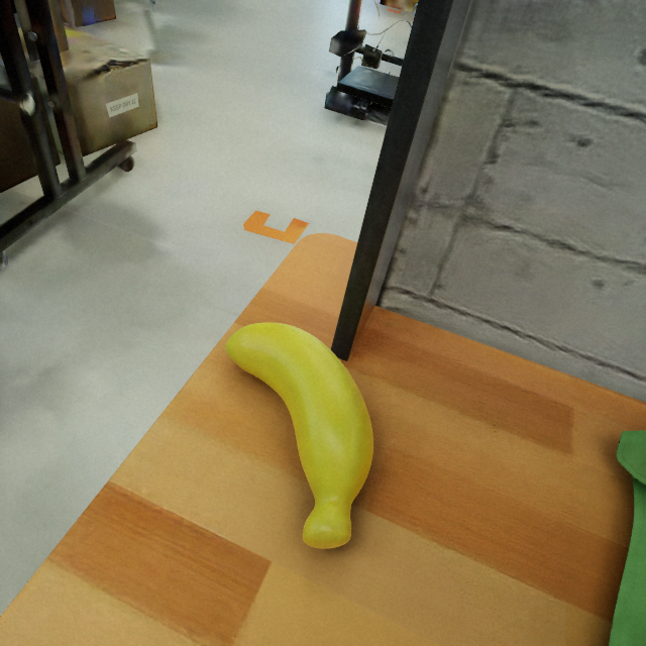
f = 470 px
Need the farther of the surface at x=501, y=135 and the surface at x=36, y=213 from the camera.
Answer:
The surface at x=36, y=213 sits farther back.
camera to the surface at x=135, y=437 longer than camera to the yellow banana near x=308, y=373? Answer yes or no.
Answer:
Yes.
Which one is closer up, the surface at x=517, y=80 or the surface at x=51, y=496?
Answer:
The surface at x=517, y=80 is the nearer one.
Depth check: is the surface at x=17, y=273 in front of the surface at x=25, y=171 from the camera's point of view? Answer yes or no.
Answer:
Yes.
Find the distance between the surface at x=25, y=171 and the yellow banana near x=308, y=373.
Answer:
Approximately 1.390 meters.
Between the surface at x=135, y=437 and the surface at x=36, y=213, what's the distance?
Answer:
Estimated: 0.610 meters.
